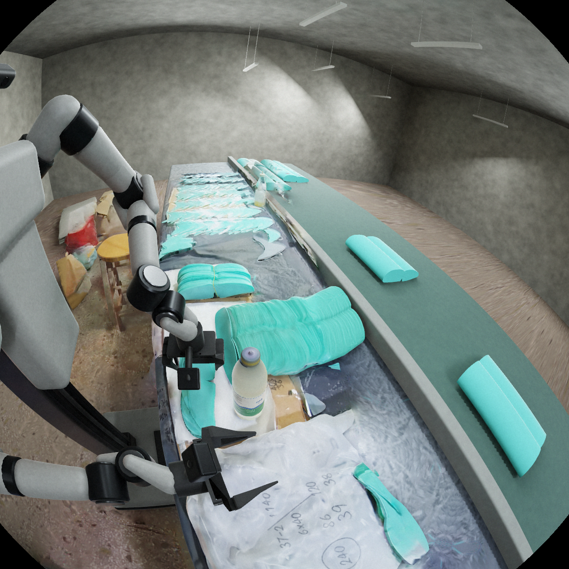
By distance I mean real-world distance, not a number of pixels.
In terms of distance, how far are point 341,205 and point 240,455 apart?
1.676 metres

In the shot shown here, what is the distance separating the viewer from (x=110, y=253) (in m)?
1.200

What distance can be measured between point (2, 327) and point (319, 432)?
0.625 metres

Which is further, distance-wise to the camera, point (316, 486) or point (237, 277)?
point (237, 277)

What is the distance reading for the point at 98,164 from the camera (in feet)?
1.192

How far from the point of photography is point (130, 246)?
40.9cm

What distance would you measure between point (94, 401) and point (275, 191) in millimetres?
1860

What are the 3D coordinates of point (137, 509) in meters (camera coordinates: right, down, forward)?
(-0.629, 0.963, 0.636)

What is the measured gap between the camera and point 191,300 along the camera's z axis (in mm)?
777

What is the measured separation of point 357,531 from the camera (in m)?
0.311

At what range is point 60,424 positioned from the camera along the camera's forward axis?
414 millimetres

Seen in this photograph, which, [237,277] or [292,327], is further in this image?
[237,277]

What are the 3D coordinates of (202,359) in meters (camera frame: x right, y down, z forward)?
(-0.167, 0.154, 0.481)

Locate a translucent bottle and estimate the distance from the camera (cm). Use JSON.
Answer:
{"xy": [249, 391], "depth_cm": 39.6}

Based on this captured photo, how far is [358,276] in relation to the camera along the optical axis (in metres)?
1.018

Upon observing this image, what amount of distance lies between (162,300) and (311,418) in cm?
40.1

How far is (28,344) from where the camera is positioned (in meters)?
0.233

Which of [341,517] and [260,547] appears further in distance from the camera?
[341,517]
